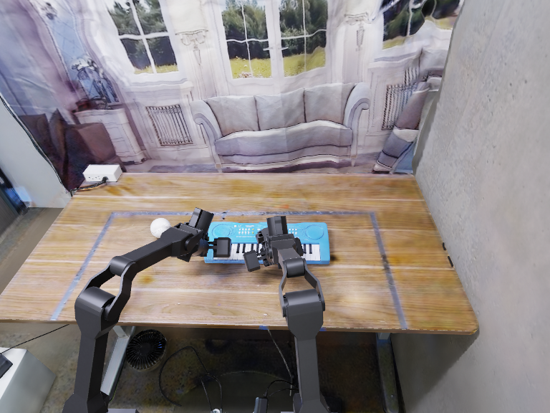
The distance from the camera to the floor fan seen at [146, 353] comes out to one hundred seventy-three centimetres.
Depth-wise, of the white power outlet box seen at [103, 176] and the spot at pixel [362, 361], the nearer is the white power outlet box seen at [103, 176].
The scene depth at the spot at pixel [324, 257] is one hundred thirteen centimetres.
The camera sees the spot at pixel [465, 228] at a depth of one hundred eight centimetres.
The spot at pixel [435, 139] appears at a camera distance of one hundred thirty-two centimetres.
